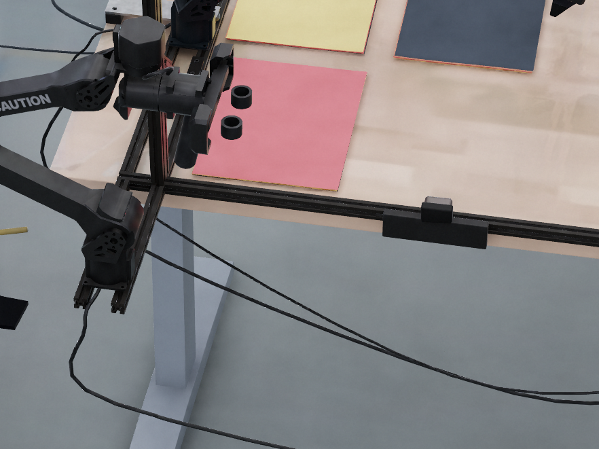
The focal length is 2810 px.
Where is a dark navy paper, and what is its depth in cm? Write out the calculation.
Pixel: (499, 15)
Edge pixels: (406, 3), (542, 18)
Size in pixels = √((542 − 406)² + (18 − 3)²) = 137 px
True size ≈ 22.9 cm
Distance from the camera = focal length × true size / size in pixels = 2810 × 22.9 / 137 = 469.7 cm
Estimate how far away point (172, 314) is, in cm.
495.7
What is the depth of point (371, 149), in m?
4.414
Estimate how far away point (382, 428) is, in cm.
505.2
